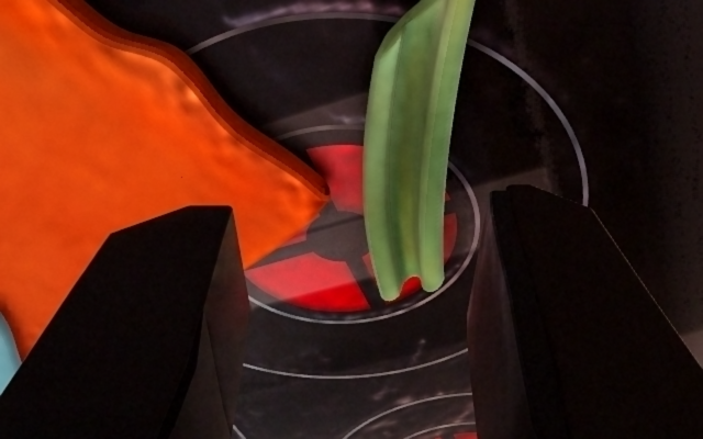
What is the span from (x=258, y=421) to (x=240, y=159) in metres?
0.102

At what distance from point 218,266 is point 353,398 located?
0.445 feet

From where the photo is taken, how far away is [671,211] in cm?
16.0

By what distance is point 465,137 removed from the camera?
0.146 m

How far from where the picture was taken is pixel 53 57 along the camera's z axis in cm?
12.4

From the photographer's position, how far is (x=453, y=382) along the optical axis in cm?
20.2

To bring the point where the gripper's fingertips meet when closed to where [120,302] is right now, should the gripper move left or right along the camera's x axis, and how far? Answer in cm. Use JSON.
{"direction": "left", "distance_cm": 2.3}

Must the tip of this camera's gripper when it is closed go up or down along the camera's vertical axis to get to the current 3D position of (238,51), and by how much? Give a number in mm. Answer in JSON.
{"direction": "up", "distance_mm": 36}

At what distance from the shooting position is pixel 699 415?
0.060 meters

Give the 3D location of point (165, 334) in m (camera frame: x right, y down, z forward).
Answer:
(-0.018, 0.011, 0.070)

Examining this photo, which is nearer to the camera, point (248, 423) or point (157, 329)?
point (157, 329)

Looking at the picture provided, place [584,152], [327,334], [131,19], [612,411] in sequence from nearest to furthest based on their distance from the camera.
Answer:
[612,411]
[131,19]
[584,152]
[327,334]

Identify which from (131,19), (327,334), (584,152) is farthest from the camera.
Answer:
(327,334)

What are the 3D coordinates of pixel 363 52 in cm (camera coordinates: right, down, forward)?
(0.2, -3.0, 13.3)

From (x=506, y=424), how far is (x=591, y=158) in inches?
3.64

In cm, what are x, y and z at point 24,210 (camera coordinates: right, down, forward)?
(-6.5, -0.2, 14.7)

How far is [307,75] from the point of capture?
0.445 feet

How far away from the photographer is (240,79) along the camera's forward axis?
0.136m

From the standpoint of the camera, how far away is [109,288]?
7.5 cm

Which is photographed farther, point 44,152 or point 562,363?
point 44,152

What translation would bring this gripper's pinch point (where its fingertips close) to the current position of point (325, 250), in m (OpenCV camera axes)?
(-0.006, 0.001, 0.073)

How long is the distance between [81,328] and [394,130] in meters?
0.079

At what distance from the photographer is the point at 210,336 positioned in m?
0.076

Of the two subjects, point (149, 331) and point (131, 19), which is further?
point (131, 19)

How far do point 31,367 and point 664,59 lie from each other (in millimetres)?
117

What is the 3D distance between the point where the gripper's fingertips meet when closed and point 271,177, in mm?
54

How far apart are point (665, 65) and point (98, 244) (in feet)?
0.383
